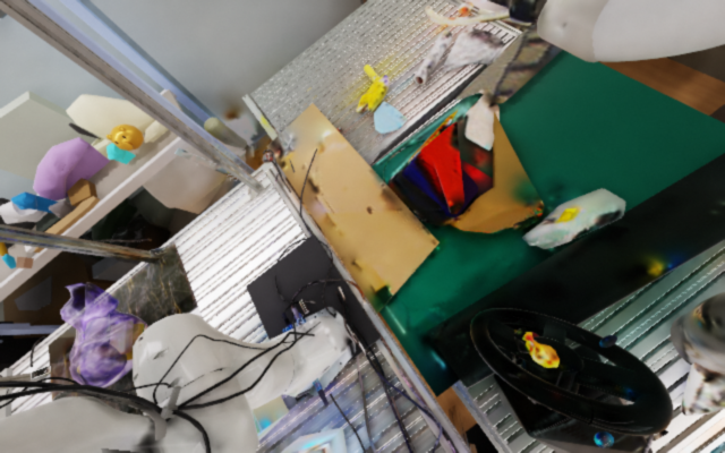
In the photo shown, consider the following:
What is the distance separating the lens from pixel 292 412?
65.4 centimetres

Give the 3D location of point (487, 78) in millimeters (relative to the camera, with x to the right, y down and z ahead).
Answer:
(403, -476, 826)

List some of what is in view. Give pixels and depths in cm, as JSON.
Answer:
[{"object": "cardboard sheet", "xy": [348, 191], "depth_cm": 85.3}, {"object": "crumpled whitish sheet", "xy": [472, 49], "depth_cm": 90.0}, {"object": "folded fabric", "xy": [408, 190], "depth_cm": 80.4}, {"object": "black ring", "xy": [586, 412], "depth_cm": 34.1}, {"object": "white bag", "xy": [607, 204], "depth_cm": 62.1}]

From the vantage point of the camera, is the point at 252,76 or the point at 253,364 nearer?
the point at 253,364

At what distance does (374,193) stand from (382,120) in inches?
11.20

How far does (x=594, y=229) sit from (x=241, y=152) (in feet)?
6.75

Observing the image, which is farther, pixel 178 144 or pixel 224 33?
pixel 224 33

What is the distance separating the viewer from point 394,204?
0.79 metres

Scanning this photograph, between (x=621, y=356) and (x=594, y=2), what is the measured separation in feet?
1.83

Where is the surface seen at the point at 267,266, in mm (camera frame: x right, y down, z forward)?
(-301, 128, 815)

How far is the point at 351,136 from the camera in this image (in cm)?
94.9

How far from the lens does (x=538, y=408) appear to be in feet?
1.52

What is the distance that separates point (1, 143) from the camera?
1233 mm

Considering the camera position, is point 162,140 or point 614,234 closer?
point 614,234

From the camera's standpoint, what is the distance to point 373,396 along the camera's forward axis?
618 millimetres

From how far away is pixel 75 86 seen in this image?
4.445ft

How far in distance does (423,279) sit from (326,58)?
103.1 cm

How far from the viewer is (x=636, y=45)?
0.31m
